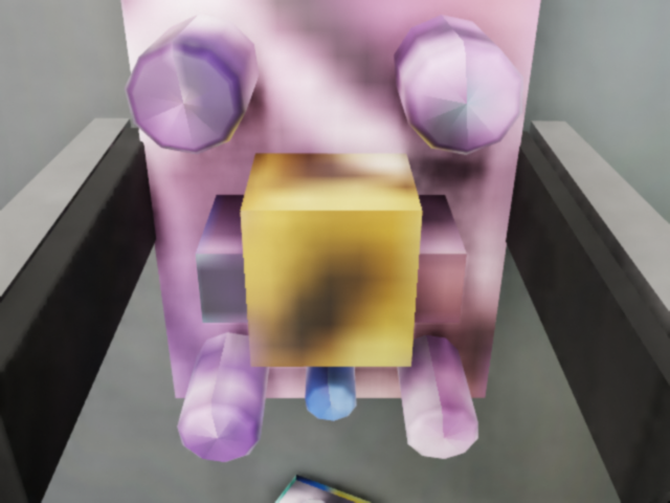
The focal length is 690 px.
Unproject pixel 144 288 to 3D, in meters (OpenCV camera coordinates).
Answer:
(-0.035, 0.007, 0.126)

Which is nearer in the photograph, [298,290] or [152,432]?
[298,290]

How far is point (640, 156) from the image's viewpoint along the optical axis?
113 millimetres

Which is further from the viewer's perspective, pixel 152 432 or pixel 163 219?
pixel 152 432

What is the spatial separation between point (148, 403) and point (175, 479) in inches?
0.88

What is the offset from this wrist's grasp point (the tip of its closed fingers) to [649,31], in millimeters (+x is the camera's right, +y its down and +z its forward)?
(48, -24, 20)

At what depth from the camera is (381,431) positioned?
14.4cm

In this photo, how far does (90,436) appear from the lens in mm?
145

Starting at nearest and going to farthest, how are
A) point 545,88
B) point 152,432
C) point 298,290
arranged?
1. point 298,290
2. point 545,88
3. point 152,432

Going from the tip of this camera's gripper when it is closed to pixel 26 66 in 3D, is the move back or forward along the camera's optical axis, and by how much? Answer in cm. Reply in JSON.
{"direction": "forward", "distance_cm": 2.2}

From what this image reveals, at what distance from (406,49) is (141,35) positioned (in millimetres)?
27

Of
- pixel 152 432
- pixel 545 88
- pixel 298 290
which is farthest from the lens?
pixel 152 432

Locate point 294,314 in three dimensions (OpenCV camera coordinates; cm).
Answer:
(-0.4, 0.6, 6.9)

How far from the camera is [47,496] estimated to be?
154 millimetres

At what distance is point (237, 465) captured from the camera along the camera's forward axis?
0.149 metres

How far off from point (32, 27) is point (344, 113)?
0.057 m

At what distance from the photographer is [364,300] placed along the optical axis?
0.068 m

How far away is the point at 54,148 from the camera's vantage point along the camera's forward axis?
0.112 meters

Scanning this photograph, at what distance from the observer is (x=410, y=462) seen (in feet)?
0.489

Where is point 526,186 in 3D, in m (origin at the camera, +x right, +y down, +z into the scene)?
(0.021, -0.007, 0.074)

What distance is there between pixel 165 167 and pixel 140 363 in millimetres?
68

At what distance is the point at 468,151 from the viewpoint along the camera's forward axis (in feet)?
0.201

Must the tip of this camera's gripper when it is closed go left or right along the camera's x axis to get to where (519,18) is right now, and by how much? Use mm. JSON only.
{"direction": "right", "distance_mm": 19}

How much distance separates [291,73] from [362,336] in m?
0.029

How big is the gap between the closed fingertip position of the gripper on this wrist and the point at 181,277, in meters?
0.022

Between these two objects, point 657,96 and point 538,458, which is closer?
point 657,96
